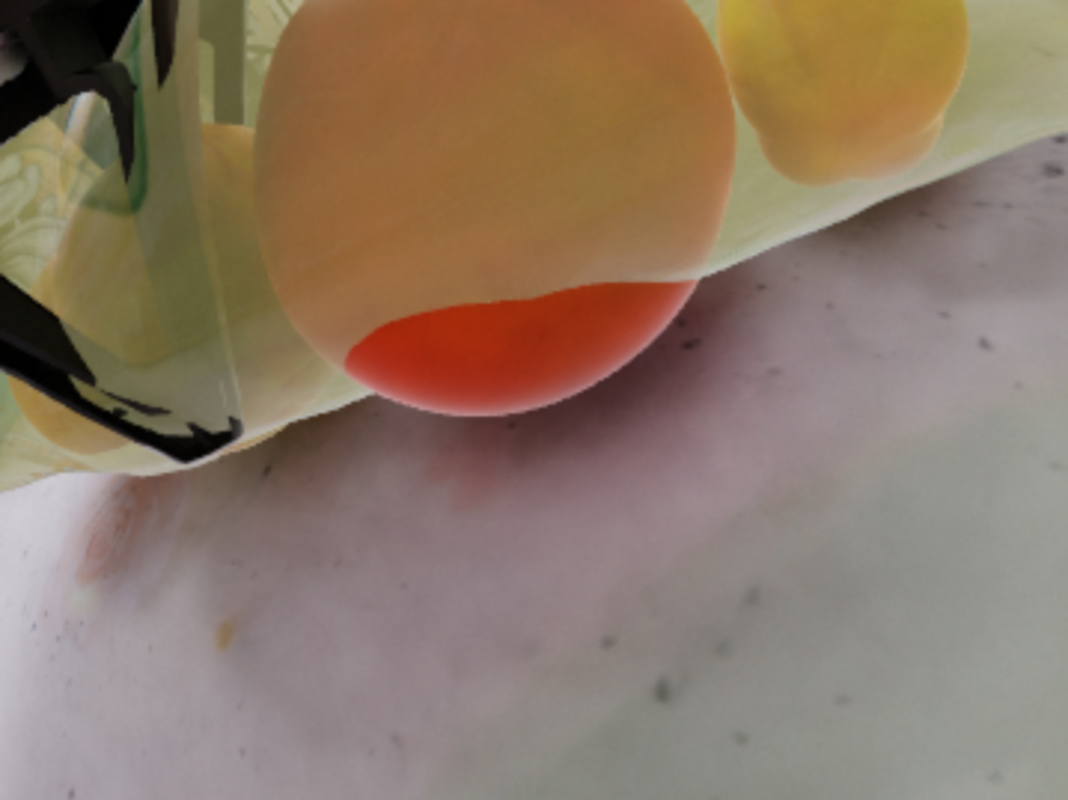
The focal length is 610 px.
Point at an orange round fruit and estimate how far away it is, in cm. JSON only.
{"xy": [528, 349], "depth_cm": 6.7}
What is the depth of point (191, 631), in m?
0.098
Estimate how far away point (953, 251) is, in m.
0.083
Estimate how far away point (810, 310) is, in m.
0.088
